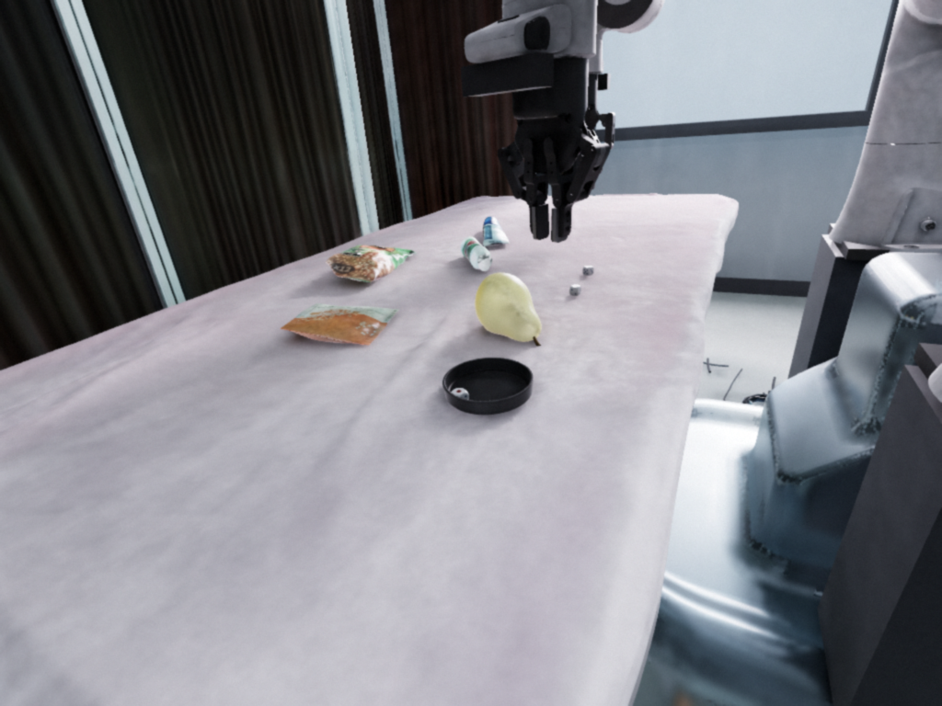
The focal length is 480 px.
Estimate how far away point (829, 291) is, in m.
0.738
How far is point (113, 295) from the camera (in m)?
0.710
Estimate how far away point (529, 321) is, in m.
0.524
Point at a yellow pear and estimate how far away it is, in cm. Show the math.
Position in the image: (509, 308)
Opposite edges: (475, 295), (537, 314)
Size in the image = √((537 − 475)² + (314 − 295)²) = 65 px
Physical size ≈ 7.4 cm
Distance from the camera = focal length × physical size / size in the image = 480 × 7.4 / 65 = 54.6 cm
